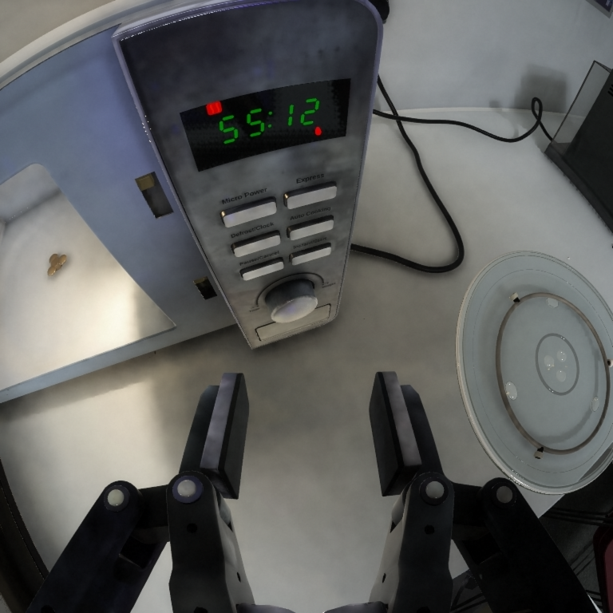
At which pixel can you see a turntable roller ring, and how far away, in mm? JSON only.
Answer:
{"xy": [539, 452], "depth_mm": 207}

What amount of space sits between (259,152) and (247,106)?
19mm

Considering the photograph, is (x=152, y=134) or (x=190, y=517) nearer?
(x=190, y=517)

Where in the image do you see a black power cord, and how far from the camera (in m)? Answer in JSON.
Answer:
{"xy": [401, 119], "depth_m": 0.384}

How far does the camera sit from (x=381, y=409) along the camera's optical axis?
9.3cm

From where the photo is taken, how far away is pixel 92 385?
0.257 metres

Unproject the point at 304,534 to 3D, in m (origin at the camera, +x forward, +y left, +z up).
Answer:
(0.205, 0.002, -0.182)

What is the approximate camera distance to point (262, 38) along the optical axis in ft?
0.208

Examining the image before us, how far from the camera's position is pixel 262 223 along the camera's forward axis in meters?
0.134

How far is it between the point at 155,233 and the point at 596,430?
0.420 metres

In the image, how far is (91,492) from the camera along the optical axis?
211mm

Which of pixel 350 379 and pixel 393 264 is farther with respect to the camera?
pixel 393 264

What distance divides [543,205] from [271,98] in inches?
18.45

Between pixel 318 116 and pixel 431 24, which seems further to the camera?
pixel 431 24

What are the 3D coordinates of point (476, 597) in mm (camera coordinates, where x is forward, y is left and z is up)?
(411, -380, -652)

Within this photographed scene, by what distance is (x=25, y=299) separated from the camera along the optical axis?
25.8cm

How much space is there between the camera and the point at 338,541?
0.202 meters

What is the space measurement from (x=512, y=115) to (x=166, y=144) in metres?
0.725

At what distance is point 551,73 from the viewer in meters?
0.404
